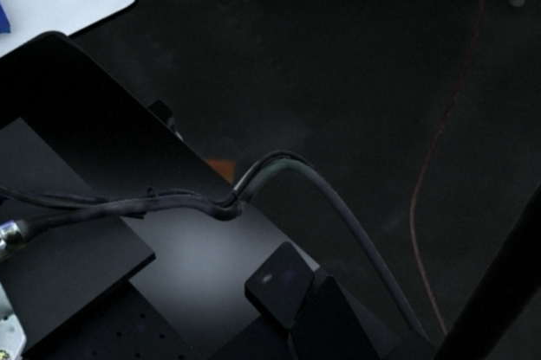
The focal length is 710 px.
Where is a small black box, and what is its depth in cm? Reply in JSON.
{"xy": [294, 285], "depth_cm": 59.7}
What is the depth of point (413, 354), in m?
0.579
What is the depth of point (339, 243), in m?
1.486
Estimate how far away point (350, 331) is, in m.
0.565
